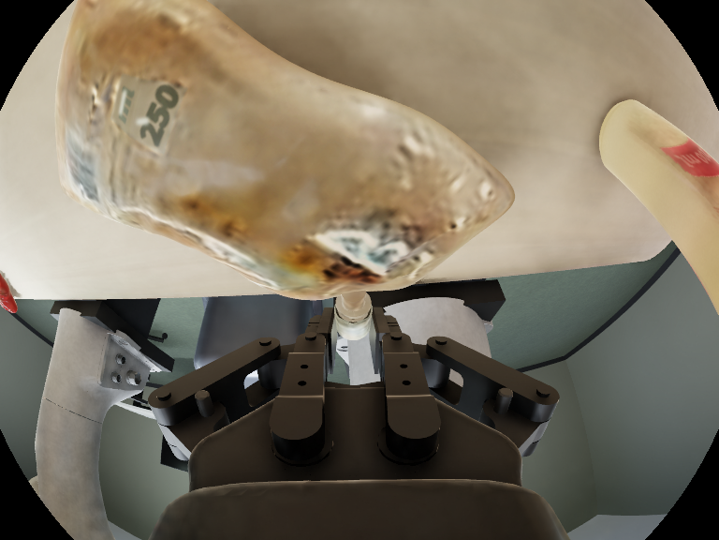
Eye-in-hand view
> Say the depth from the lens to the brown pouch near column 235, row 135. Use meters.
0.062 meters.
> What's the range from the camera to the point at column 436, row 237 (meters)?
0.097 meters.
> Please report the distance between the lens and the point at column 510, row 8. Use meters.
0.075 meters.
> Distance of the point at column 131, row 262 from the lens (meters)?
0.200 meters.
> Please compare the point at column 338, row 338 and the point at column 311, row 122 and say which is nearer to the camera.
The point at column 311, row 122.
